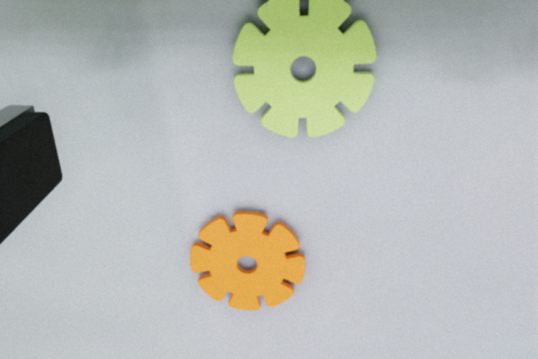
fingertips to the lime green snowflake block at column 257, row 86 (inches) ... 1.6
the orange snowflake block at column 239, row 281 side relative to gripper (left/right) ... left
EE vertical move in image to aim at the orange snowflake block at column 239, row 281 ... down
Image-frame vertical shift to point the fingers at pixel column 376, row 252 ... down
L/R of pixel column 376, row 252 w.r.t. gripper ... right
the orange snowflake block at column 239, row 281 along-axis offset from fingertips (inches) ... 1.4
